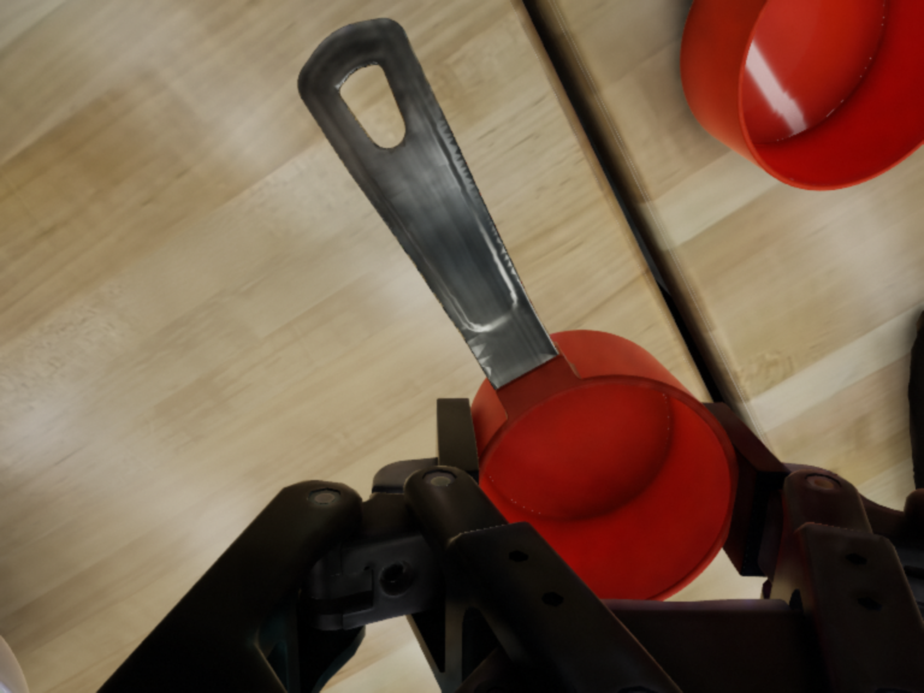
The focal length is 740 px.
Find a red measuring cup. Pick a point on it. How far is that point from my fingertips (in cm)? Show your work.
Where the fingertips would meet: at (574, 436), depth ≈ 17.3 cm
Red measuring cup: at (665, 466), depth ≈ 17.5 cm
Forward = object depth - fingertip depth = 17.5 - 17.3 = 0.2 cm
Right of the fingertips ≈ 2.2 cm
Down from the fingertips ≈ 0.7 cm
Total distance = √(forward² + right² + down²) = √(0.2² + 2.2² + 0.7²) = 2.3 cm
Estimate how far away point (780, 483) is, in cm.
13.4
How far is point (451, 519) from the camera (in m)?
0.110
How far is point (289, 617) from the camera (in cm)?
9.7
